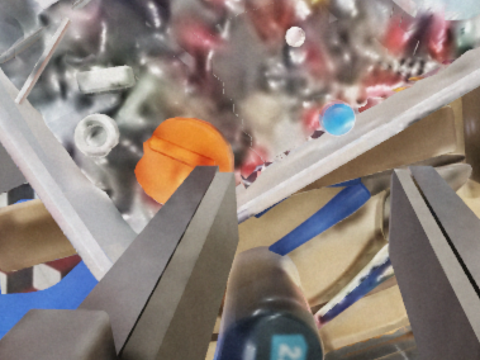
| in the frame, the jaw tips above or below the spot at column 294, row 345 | above |
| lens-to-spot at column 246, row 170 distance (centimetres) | 14 |
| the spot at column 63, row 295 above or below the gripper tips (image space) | below |
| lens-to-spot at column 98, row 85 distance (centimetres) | 12 |
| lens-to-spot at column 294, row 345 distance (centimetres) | 16 |
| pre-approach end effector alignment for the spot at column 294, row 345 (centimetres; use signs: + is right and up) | (0, -9) |
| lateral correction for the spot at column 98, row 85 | left |
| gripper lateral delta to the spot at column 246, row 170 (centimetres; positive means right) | -2 |
